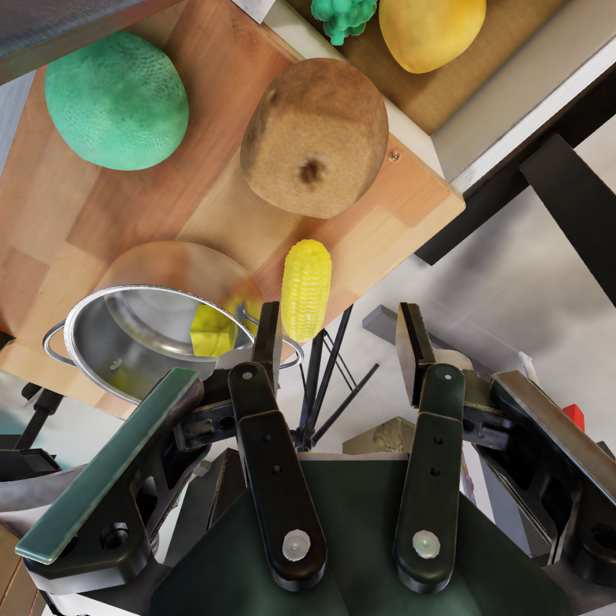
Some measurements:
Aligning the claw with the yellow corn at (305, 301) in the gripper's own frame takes 1.8 centimetres left and 6.1 centimetres down.
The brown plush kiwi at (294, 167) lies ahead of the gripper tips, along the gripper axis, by 6.7 centimetres.
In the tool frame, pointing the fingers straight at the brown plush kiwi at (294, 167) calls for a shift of 2.0 centimetres left and 4.4 centimetres up.
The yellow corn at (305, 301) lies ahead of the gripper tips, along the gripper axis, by 10.9 centimetres.
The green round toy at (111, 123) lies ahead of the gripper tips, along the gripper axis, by 6.4 centimetres.
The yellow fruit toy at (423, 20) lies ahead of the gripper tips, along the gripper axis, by 14.4 centimetres.
